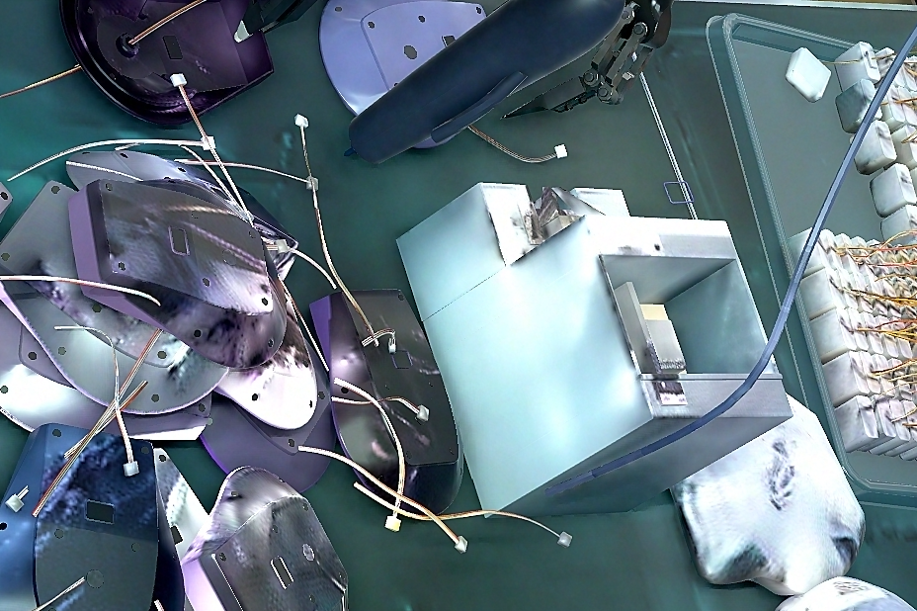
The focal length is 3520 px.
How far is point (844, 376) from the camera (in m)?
2.322
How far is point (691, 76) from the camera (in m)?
2.395
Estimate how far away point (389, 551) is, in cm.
199.8
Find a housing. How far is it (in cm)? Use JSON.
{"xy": [119, 229], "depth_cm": 183.7}
